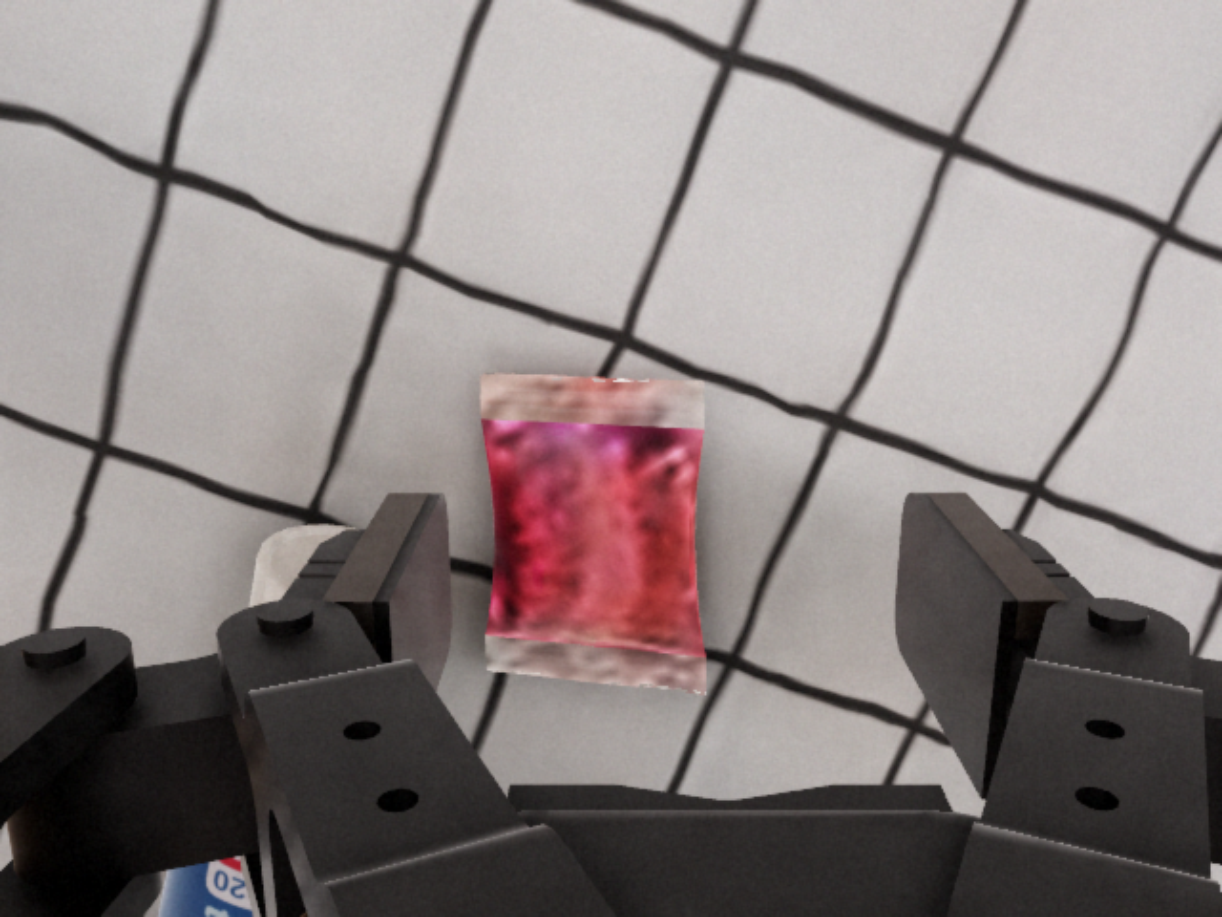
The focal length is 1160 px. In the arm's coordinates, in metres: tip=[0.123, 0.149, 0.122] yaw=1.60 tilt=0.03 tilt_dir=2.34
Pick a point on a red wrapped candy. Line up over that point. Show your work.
Red wrapped candy: pixel (568, 463)
Spot straight below the gripper: (657, 483)
Error right in the image ≈ -0.014 m
Error up in the image ≈ 0.003 m
Image right, in the arm's axes = (cos(yaw), sin(yaw)) = (cos(1.60), sin(1.60)) = (-0.029, 1.000)
Image up, in the arm's axes = (-sin(yaw), cos(yaw)) = (-1.000, -0.029)
Move = error right × image right + error up × image up = -0.014 × (-0.029, 1.000) + 0.003 × (-1.000, -0.029) = (-0.003, -0.014) m
Target = tip + move = (0.123, 0.149) + (-0.003, -0.014) = (0.120, 0.135) m
Length of the move = √((-0.003)² + (-0.014)²) = 0.014 m
Lined up to begin with (within 0.02 m)? 0.014 < 0.02, so yes
